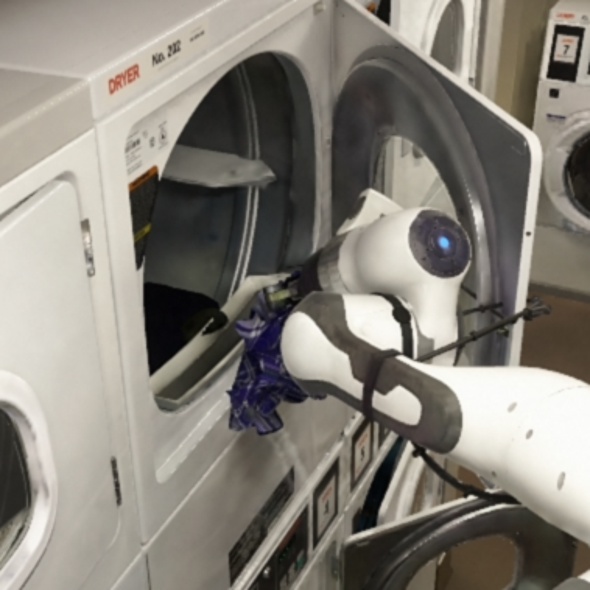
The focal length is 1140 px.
Estimate how far from the lens the point at 357,39 is. Measure in meters. Digits only.
1.59

Estimate how far from the lens the point at 125,25 is. Measure in meters. Digits only.
1.26

Estimate how far from the lens the point at 243,568 is. Measure in meters. Digits only.
1.76

Estimate how far from the lens the point at 379,246 is. Measure in meters. Digits only.
1.12

Estimate how far from the lens the point at 365,567 is. Measure in meters. Digits only.
2.22

